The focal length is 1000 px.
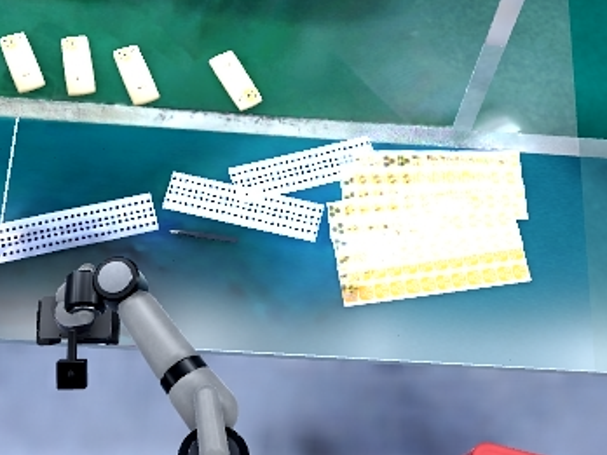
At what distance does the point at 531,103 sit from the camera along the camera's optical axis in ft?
6.73

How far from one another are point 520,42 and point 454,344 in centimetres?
69.6

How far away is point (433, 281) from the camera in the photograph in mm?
1872

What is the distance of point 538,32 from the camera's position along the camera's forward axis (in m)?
2.12

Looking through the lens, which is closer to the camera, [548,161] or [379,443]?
[548,161]

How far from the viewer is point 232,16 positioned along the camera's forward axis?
210.0cm

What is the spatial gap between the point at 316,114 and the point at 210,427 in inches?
37.16

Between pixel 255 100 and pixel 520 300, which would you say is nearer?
pixel 520 300

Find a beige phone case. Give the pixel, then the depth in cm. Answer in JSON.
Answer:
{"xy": [82, 72], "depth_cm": 201.5}

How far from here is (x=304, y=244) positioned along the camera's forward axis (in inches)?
74.55

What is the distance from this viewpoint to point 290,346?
1811 millimetres

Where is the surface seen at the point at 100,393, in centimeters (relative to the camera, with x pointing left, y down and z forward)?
(51.1, 41.7, 251.7)

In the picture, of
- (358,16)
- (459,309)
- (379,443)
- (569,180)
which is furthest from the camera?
(379,443)

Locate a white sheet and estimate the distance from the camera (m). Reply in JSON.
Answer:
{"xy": [6, 237], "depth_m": 1.866}

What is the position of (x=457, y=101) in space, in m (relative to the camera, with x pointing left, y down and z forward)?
(-0.317, -0.258, 2.044)

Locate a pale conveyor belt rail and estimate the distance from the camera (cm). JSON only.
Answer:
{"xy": [452, 138], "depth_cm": 200.4}

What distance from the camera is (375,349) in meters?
1.82

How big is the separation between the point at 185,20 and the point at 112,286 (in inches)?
36.11

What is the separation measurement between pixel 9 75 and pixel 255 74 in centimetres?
48.9

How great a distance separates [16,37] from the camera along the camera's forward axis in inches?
80.32
